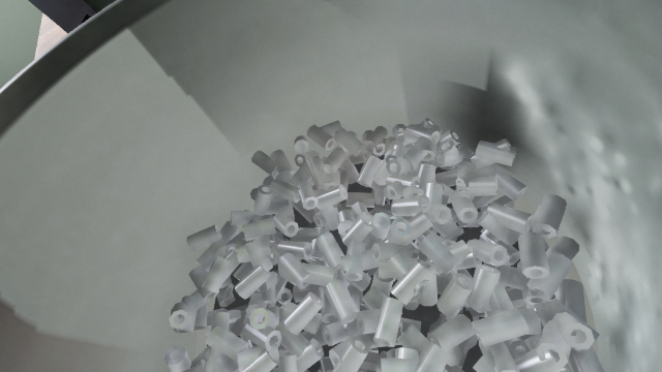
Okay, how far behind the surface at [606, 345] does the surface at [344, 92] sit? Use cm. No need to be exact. 4 cm
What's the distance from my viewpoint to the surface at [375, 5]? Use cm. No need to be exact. 9 cm
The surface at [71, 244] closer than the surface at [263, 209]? yes
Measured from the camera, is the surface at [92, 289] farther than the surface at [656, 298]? yes
